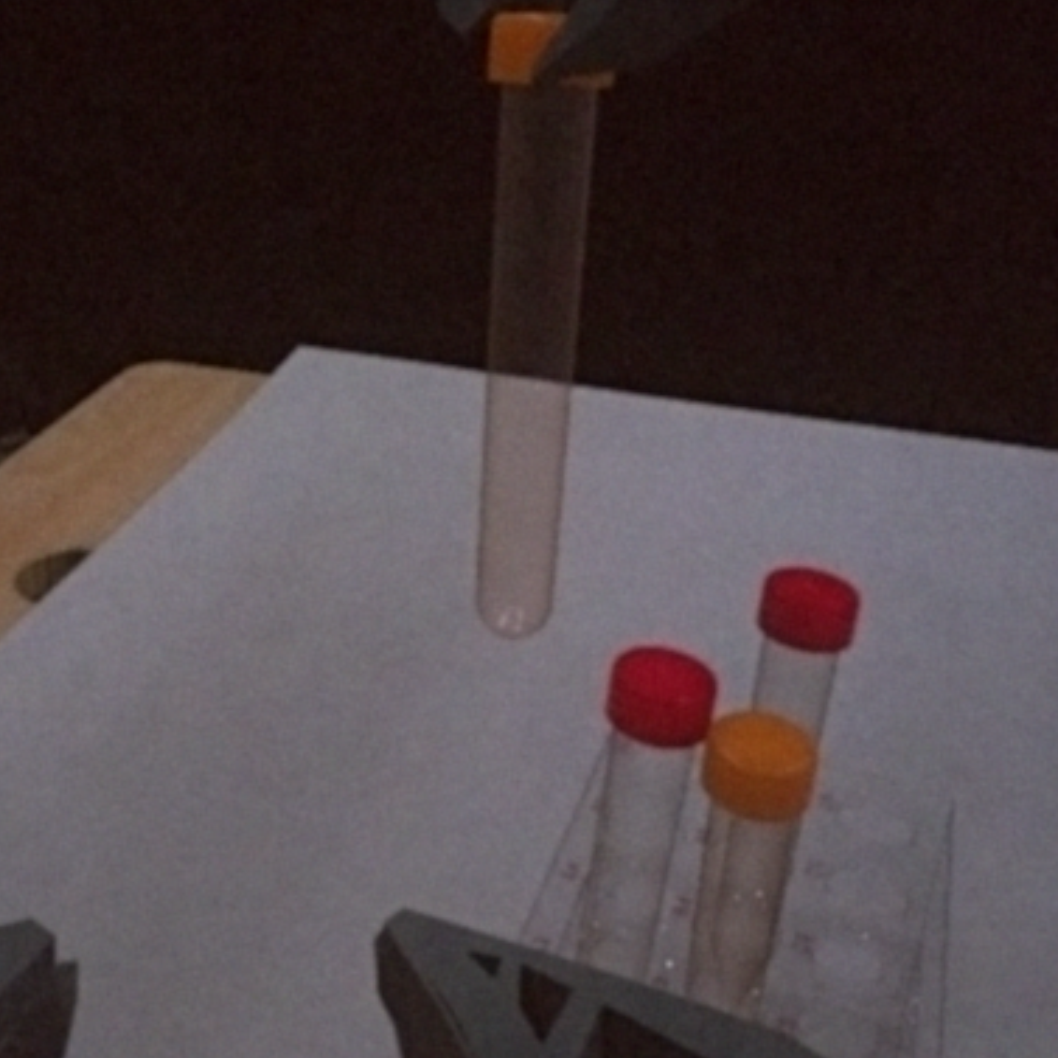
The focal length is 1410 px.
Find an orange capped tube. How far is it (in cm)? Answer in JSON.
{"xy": [517, 467], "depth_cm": 24.9}
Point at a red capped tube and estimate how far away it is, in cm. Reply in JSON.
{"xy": [627, 840], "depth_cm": 28.1}
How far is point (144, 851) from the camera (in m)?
0.40
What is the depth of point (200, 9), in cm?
158.9
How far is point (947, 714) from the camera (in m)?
0.48
